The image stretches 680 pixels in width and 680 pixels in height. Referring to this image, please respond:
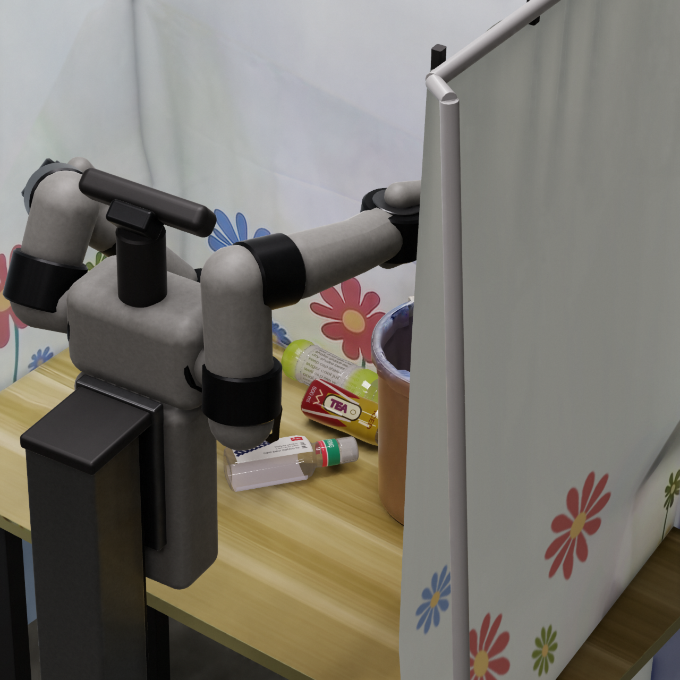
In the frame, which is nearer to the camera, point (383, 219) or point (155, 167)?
point (383, 219)

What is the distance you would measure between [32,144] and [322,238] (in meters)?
0.918

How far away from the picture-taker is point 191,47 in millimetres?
3867

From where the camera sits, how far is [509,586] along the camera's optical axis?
3270 mm

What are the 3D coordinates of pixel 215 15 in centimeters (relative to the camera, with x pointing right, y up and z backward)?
(-18.5, 48.5, -379.9)

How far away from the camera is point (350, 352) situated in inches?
156.52

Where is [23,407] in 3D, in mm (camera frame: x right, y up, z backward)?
(-488, -104, -3920)

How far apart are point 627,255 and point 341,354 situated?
0.880m

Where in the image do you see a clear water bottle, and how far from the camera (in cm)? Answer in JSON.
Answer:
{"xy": [288, 452], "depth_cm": 374.5}

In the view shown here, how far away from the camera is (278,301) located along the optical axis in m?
2.994

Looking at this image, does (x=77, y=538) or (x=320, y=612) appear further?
(x=320, y=612)

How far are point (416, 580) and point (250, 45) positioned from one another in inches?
42.01

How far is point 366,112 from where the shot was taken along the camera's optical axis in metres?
3.702

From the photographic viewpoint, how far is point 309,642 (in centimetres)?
348.2

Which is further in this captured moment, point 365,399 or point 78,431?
point 365,399

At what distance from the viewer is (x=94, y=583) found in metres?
3.112

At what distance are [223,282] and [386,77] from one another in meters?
0.779

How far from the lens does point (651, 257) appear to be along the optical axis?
10.664 feet
